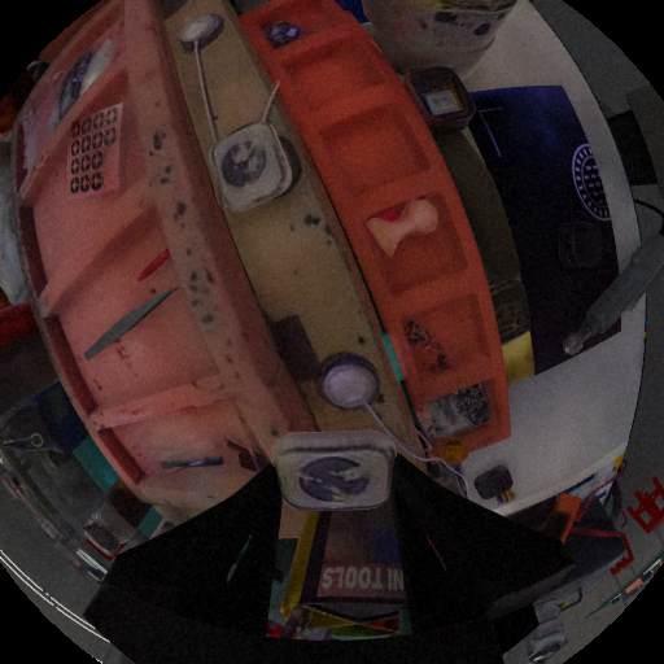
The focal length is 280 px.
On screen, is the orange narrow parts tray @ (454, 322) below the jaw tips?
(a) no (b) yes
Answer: a
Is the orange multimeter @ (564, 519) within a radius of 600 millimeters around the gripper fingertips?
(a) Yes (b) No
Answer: a
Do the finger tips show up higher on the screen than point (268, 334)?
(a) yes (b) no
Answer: b
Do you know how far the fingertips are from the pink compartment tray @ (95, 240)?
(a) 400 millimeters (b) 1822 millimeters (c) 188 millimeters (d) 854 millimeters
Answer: c
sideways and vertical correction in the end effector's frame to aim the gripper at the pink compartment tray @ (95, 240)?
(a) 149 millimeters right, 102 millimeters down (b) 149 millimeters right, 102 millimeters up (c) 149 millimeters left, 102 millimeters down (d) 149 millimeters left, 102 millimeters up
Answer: d
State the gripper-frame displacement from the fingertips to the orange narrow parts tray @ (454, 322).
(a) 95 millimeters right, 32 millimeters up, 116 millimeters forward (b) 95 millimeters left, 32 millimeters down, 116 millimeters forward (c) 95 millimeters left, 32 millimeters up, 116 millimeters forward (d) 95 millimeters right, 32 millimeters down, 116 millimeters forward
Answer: a
